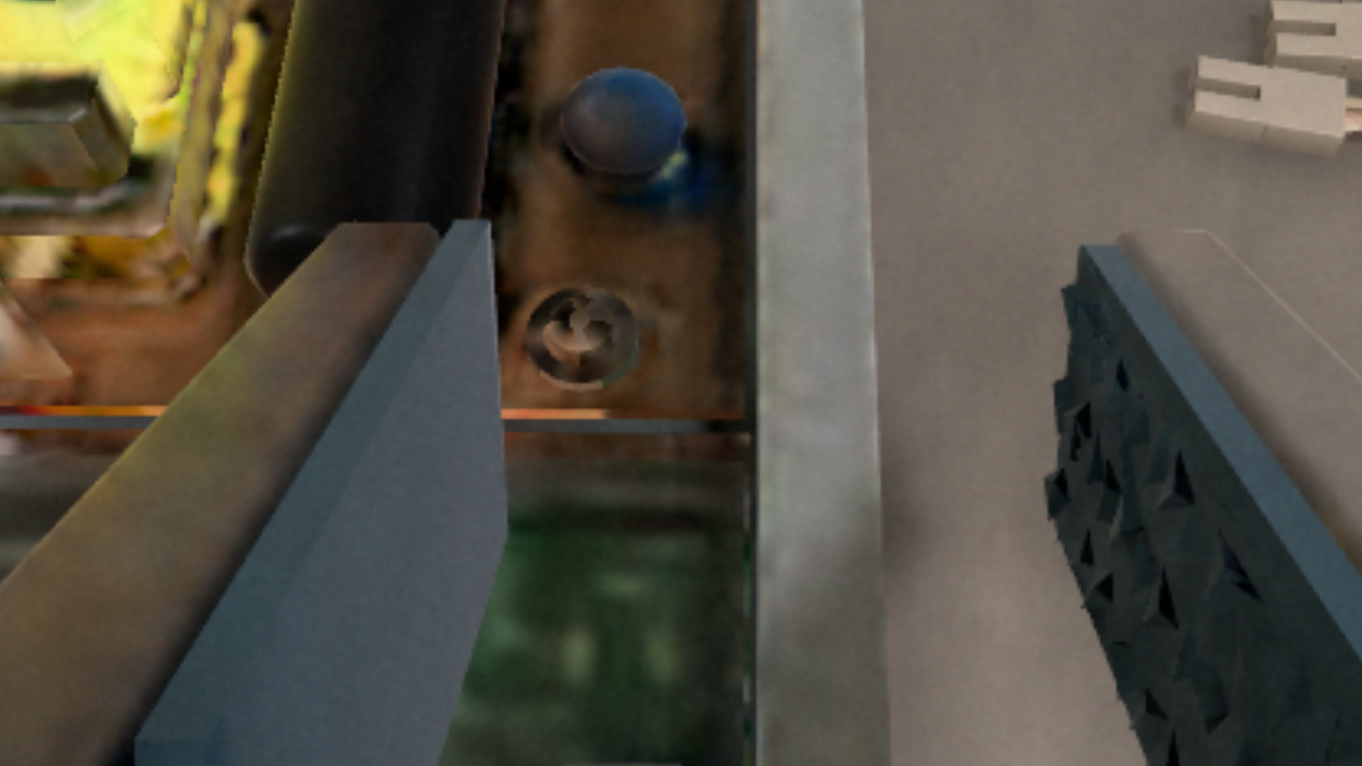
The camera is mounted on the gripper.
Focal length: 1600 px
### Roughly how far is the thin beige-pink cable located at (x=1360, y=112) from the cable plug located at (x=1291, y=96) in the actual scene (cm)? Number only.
0.6

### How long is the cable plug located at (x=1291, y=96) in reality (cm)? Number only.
1.4

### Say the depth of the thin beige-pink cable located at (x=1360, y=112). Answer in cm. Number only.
14.0

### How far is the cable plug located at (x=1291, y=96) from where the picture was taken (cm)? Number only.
14.0

